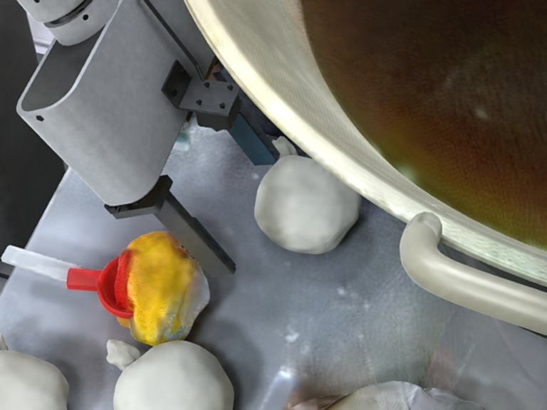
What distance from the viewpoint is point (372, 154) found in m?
0.656

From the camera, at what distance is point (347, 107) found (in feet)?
2.413

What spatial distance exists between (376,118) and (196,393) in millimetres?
232

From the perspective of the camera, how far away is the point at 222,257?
0.846 meters

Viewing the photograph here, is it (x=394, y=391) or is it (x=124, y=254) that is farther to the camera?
(x=124, y=254)

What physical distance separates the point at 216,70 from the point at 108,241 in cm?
18.0

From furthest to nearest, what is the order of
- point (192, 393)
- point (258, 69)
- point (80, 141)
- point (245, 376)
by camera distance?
1. point (245, 376)
2. point (192, 393)
3. point (80, 141)
4. point (258, 69)

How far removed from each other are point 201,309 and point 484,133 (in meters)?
0.271

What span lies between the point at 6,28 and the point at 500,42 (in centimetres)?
74.9

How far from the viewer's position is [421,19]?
0.775m

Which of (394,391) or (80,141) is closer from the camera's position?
(80,141)

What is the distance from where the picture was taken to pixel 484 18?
2.542ft

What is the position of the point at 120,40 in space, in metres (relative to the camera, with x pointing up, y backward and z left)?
(0.101, -0.767, 0.093)

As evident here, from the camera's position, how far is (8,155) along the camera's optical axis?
4.800 feet

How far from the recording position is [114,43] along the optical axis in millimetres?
761

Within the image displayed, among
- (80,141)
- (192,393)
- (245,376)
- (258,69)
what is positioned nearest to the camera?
(258,69)

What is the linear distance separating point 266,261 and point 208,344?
0.082m

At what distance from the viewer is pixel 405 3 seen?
783mm

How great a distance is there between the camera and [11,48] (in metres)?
1.396

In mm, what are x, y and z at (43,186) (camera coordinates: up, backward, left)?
(23, -1590, 292)

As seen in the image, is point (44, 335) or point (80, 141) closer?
point (80, 141)

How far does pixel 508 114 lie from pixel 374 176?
0.183 meters

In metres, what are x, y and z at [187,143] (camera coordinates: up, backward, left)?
(0.050, -1.017, 0.070)
